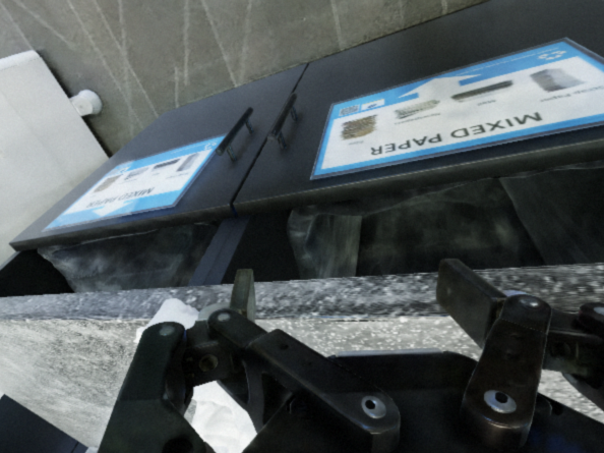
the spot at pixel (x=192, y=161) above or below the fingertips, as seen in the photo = Above
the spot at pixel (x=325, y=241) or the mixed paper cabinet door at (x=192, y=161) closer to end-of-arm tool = The spot at pixel (x=325, y=241)
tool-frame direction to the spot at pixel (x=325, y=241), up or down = Down
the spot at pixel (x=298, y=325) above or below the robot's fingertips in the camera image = Below
